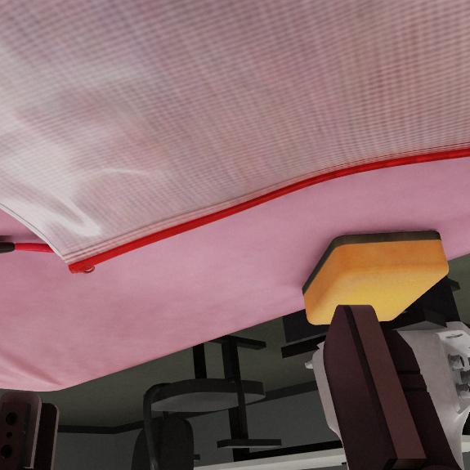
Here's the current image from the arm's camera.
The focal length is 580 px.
how far to the yellow sponge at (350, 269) from the fingertips
[centimeters] Answer: 26.6
Fingers closer to the surface at (357, 5) or the surface at (423, 228)? Answer: surface at (357, 5)
